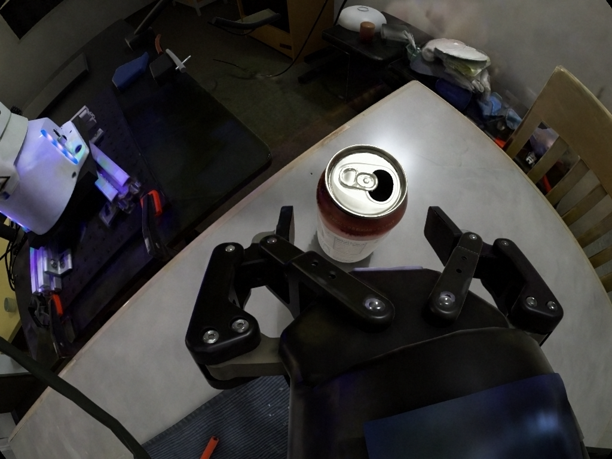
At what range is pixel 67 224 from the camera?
31.6 cm

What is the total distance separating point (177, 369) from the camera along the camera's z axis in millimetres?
237

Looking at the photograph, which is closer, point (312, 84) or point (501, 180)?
point (501, 180)

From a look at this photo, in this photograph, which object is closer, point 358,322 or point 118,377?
point 358,322

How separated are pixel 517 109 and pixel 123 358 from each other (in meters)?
1.34

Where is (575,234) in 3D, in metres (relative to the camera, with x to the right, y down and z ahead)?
(1.390, 0.026, 0.827)

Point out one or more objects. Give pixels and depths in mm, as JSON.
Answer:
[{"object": "chair", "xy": [563, 97], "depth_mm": 225}, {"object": "blue case", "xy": [125, 75], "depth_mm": 424}]

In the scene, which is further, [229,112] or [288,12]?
[288,12]

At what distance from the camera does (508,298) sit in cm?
9.6

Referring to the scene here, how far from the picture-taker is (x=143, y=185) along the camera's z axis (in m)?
0.33

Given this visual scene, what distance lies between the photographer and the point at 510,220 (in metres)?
0.27

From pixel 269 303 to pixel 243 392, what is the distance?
0.10 meters

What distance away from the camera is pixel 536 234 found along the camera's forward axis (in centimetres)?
26.1

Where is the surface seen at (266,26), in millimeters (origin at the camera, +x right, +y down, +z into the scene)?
(-254, -1315, 1317)

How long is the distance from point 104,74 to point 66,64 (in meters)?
0.52

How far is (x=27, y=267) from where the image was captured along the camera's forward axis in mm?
309

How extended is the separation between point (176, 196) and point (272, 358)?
318 mm

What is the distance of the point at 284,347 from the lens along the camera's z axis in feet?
0.23
